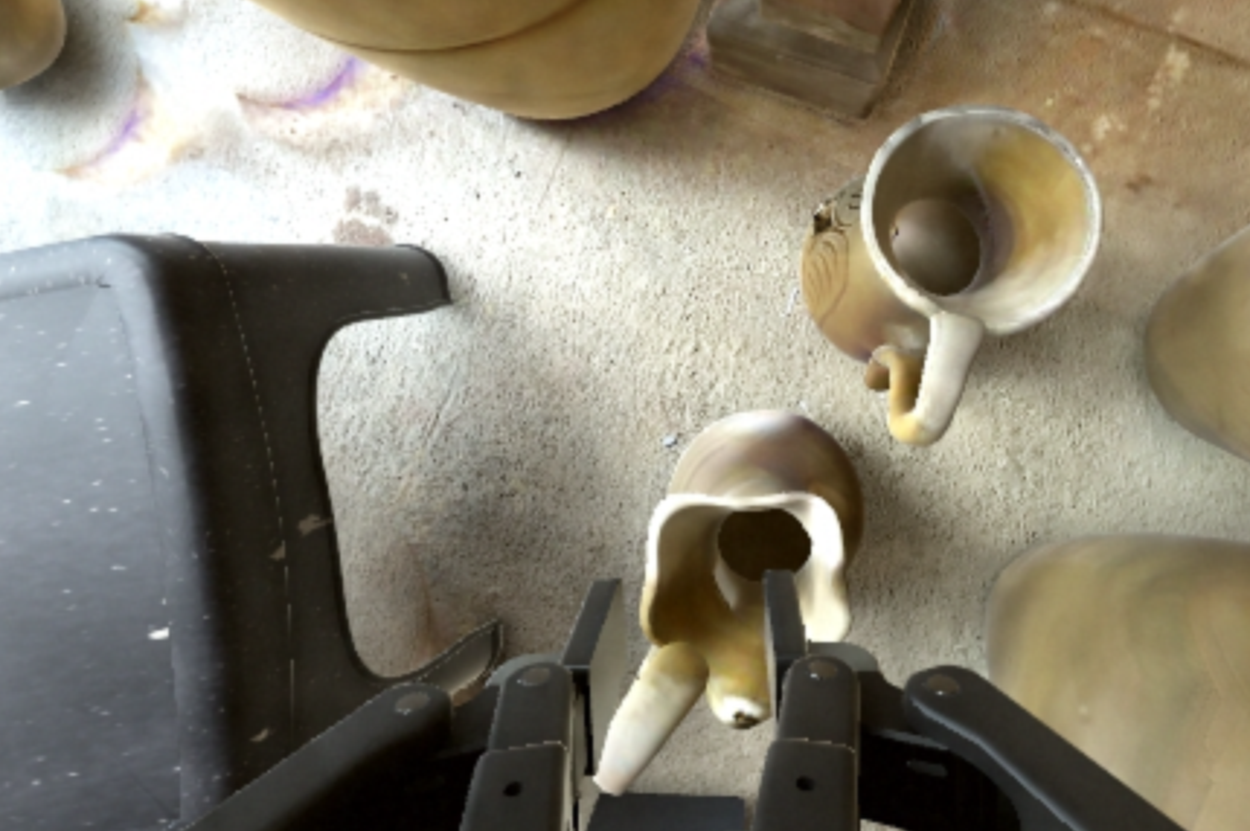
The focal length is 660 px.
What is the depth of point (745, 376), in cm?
60.4
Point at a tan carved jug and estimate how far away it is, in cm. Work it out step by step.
Pixel: (882, 262)
Endpoints: (866, 172), (1024, 331)
Apparent size = √((1024 − 866)² + (331 − 172)²) = 224 px
Physical size ≈ 12.0 cm
Depth = focal length × physical size / apparent size = 660 × 12.0 / 224 = 35.4 cm
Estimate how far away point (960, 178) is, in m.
0.41
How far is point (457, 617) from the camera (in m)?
0.61
